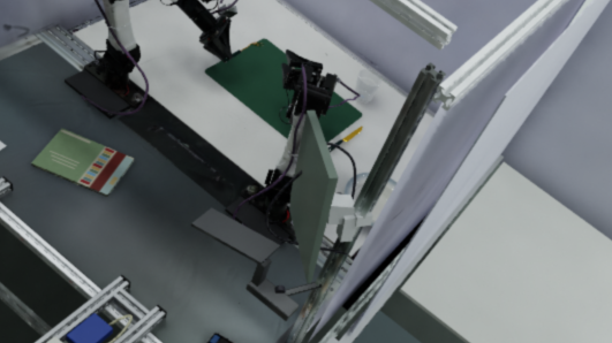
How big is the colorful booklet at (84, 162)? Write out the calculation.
Physical span ~ 21.0 cm
Endpoints: (46, 146), (121, 178)
Span in pixels = sqrt((121 - 46)**2 + (178 - 146)**2) = 82 px
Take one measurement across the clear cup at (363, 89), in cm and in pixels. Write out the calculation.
Physical span ~ 11.6 cm
Endpoints: (358, 101), (373, 70)
Span in pixels = sqrt((373 - 358)**2 + (101 - 70)**2) = 34 px
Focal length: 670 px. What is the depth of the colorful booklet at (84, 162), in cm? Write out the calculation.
Depth = focal length * physical span / span in pixels = 670 * 21.0 / 82 = 171.6 cm
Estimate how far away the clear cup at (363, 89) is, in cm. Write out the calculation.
Depth = focal length * physical span / span in pixels = 670 * 11.6 / 34 = 228.6 cm
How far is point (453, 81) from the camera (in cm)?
97.8
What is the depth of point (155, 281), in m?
1.655
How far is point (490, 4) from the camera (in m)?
2.061
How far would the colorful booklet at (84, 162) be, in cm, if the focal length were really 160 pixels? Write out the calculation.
Depth = focal length * physical span / span in pixels = 160 * 21.0 / 82 = 41.0 cm
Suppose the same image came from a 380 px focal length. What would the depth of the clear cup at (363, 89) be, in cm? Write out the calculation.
Depth = focal length * physical span / span in pixels = 380 * 11.6 / 34 = 129.6 cm
